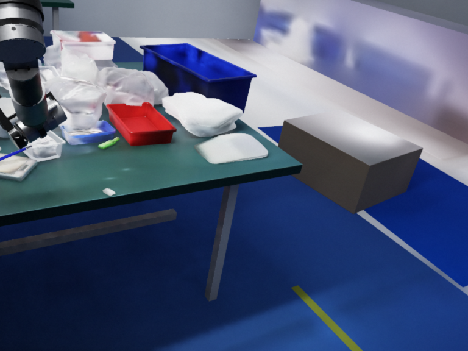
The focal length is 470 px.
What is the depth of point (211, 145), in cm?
165.7
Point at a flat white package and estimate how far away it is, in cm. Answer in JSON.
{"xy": [229, 148], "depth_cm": 165.1}
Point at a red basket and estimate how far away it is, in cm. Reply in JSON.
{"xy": [134, 120], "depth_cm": 176.7}
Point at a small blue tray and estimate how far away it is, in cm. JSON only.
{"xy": [102, 128], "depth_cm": 162.4}
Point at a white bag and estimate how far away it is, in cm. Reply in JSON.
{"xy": [210, 116], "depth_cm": 172.5}
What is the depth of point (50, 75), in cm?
169.3
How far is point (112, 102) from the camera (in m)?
1.73
